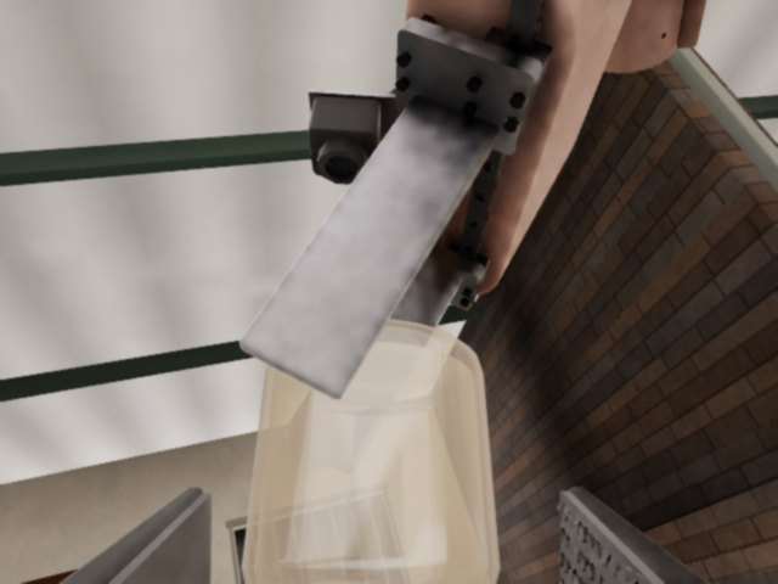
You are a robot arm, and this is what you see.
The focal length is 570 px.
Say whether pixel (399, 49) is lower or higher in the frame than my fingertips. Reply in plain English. In the frame, pixel (399, 49) appears higher than the fingertips.
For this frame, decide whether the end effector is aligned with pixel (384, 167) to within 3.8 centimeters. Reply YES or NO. NO
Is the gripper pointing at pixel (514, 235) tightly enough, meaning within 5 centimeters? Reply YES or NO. NO
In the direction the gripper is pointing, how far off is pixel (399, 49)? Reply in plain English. I'd say 0.9 centimeters.
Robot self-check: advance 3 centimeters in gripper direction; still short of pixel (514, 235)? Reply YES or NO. YES
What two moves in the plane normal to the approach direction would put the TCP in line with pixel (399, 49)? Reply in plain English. You'd go 0.3 centimeters to the right and 12.5 centimeters up.
